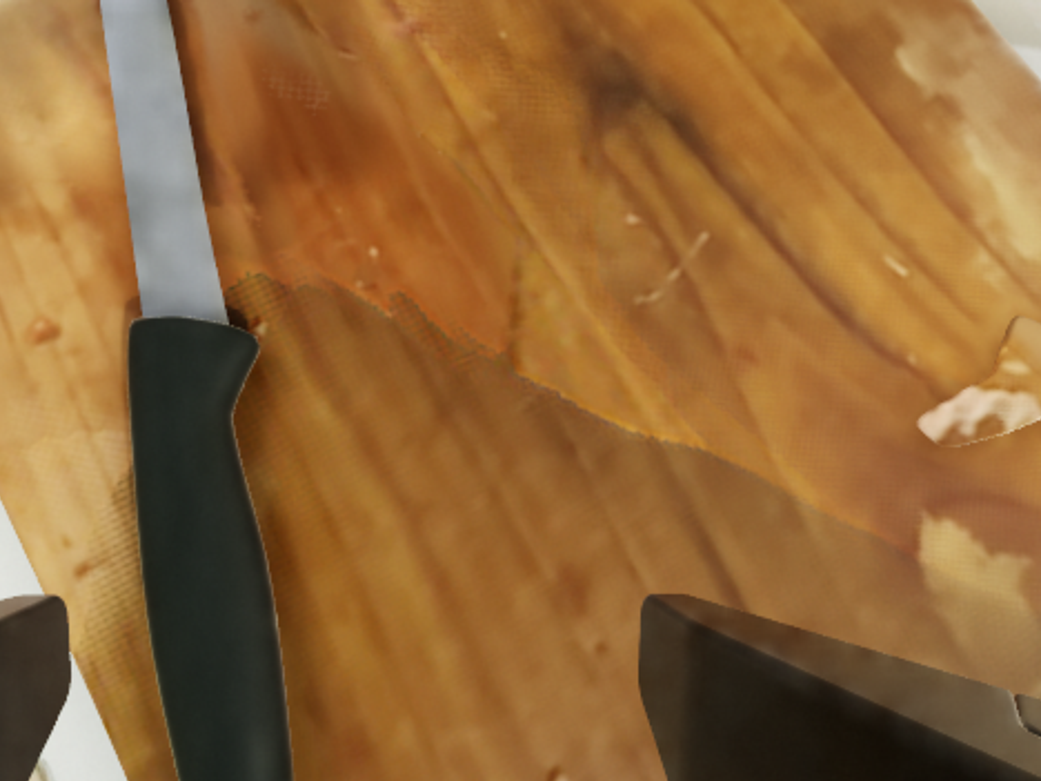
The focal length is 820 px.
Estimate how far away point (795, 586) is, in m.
0.20
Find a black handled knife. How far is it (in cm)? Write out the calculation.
Location: (185, 521)
Edges: (129, 406), (237, 397)
Size in the image = √((237 - 129)² + (406 - 397)²) = 108 px
Actual size ≈ 2.6 cm
Distance = focal length · actual size / size in the image = 820 · 2.6 / 108 = 19.7 cm
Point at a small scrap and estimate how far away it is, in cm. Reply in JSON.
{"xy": [995, 406], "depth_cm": 20.6}
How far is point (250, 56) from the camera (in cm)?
23.1
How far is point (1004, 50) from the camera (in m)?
0.23
